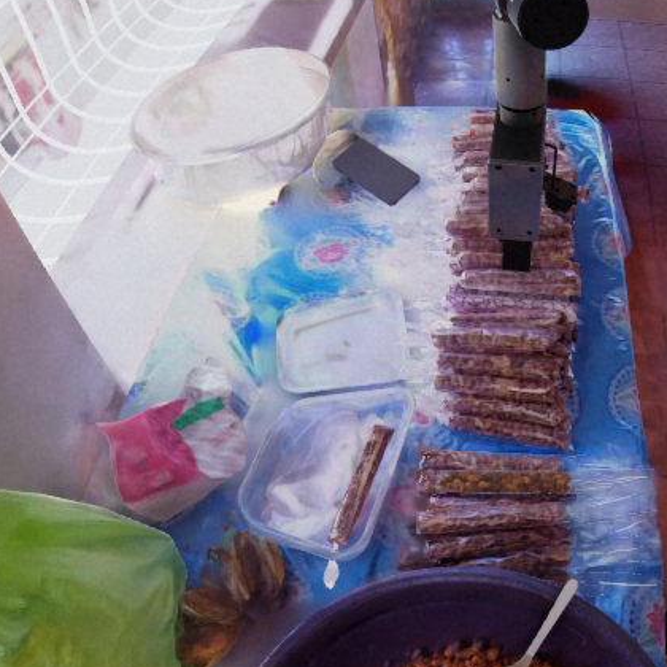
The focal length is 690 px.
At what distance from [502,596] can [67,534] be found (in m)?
0.35

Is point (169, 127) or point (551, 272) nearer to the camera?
point (551, 272)

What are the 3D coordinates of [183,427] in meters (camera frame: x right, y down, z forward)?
(-0.162, 0.101, 0.721)

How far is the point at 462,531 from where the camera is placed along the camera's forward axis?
0.61 metres

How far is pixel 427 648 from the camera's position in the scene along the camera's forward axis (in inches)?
21.48

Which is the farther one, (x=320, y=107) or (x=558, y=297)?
(x=320, y=107)

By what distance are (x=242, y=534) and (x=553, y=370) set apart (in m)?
0.34

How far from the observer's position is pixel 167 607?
0.54m

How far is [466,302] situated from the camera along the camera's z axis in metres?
0.69

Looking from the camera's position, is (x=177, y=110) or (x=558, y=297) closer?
(x=558, y=297)

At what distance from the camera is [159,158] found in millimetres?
942

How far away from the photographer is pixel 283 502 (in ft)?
2.19

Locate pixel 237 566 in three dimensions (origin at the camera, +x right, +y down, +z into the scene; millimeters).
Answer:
(-89, 213, 599)

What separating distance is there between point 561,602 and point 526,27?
1.343 feet

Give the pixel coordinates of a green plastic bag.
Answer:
(56, 636)

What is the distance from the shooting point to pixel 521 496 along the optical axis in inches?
24.32

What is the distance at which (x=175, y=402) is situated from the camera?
710mm

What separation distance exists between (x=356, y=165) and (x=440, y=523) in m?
0.56
